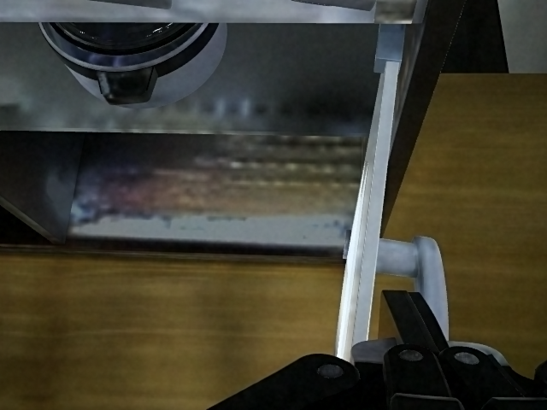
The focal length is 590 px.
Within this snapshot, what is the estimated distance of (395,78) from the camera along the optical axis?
0.810 ft

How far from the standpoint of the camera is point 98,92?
407 millimetres

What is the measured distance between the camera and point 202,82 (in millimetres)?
420

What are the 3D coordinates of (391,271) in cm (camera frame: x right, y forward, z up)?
(4.7, 23.7, -2.6)

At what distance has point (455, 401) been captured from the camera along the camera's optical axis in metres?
0.099

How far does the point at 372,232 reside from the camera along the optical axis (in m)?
0.224

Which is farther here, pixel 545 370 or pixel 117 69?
pixel 117 69

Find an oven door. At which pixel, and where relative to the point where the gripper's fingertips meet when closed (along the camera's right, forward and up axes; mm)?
[407, 262], offset (18, 65, 11)

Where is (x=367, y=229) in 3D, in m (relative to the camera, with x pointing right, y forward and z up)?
(0.035, 0.224, -0.009)

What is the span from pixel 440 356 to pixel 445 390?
0.054ft

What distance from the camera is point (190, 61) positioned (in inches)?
15.22

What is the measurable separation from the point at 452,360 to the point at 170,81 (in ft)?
1.022

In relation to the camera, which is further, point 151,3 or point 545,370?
point 151,3

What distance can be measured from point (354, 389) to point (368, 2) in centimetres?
14.0

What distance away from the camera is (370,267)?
0.219 meters

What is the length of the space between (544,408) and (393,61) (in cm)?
17.8

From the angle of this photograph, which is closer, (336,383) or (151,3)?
(336,383)

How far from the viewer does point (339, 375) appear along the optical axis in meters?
0.115
